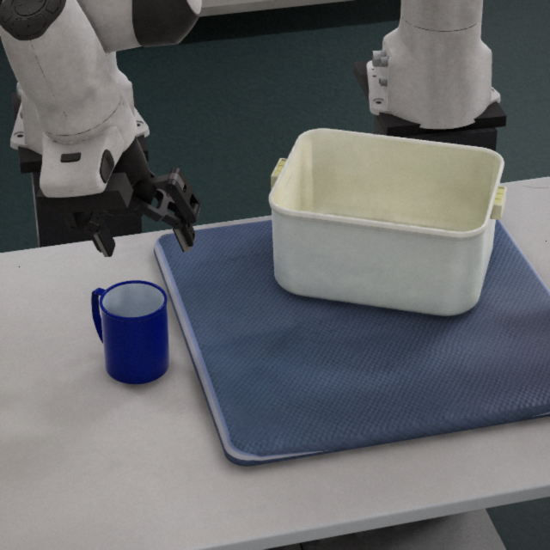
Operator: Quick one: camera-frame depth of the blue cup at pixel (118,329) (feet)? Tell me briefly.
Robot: Close to 5.6ft.
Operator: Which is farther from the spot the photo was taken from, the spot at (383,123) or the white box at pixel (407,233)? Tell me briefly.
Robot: The spot at (383,123).
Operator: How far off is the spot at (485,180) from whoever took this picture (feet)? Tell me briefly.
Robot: Somewhere near 6.3ft.
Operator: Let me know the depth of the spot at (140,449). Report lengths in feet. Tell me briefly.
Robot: Around 5.5ft.
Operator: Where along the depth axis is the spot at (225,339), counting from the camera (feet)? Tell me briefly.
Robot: Depth: 5.9ft.
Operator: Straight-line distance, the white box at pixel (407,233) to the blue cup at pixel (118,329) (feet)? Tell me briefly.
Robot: I'd say 1.1ft.
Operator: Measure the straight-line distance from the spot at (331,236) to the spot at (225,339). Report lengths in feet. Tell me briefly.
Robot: Best guess: 0.5ft.
